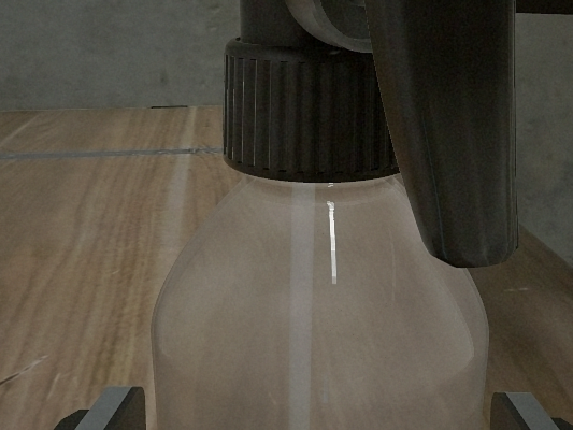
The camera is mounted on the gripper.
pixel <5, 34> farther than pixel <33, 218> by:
348 millimetres
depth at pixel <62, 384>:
284 millimetres
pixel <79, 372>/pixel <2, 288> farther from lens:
pixel <2, 288>
